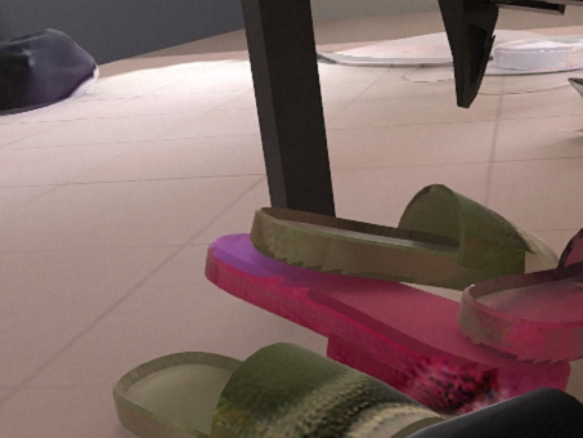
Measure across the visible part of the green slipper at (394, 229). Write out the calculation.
Physical span ~ 21.0 cm
Edge pixels: (254, 211), (554, 251)
Apparent span = sqrt((554 - 254)**2 + (251 - 211)**2) = 303 px
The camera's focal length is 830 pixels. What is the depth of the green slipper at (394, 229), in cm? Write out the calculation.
Depth = focal length * physical span / apparent span = 830 * 21.0 / 303 = 57.5 cm
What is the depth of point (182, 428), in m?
0.45
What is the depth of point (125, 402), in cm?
47.8
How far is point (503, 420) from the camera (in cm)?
33.4
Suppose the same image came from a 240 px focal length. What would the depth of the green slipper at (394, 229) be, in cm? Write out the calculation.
Depth = focal length * physical span / apparent span = 240 * 21.0 / 303 = 16.6 cm
